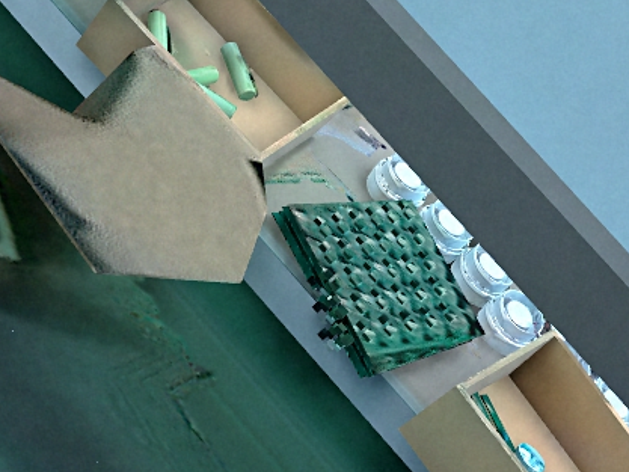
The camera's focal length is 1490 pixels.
### Which is closer: the point at <628, 234>, the point at <121, 122>?
the point at <628, 234>

### Which is closer: the point at <456, 350>, the point at <110, 419>?
the point at <110, 419>

### How far back from the lens is the point at <570, 306>?
46.1 cm

### Depth to the point at <557, 223>, please.
45.3 cm

